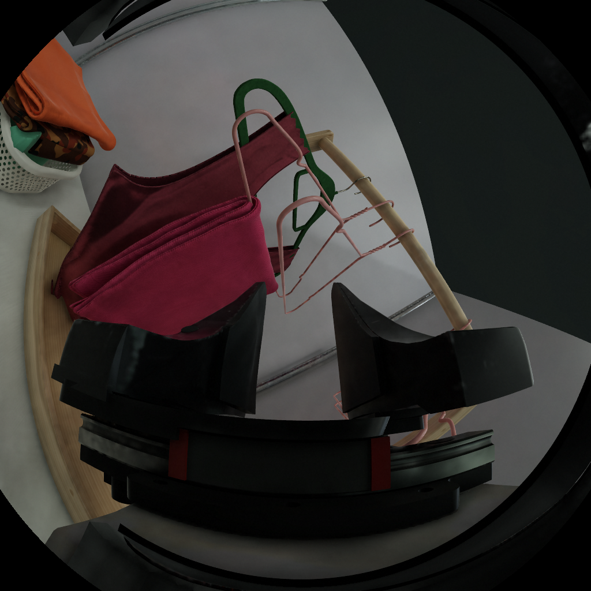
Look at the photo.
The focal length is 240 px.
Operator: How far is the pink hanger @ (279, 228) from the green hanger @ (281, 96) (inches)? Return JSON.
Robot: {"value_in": 6.0}
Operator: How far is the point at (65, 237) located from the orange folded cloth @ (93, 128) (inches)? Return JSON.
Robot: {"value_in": 8.2}
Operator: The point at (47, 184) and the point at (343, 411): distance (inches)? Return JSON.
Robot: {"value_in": 21.8}
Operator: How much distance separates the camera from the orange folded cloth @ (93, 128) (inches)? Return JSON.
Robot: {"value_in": 9.8}
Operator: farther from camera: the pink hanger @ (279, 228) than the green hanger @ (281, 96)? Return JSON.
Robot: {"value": false}
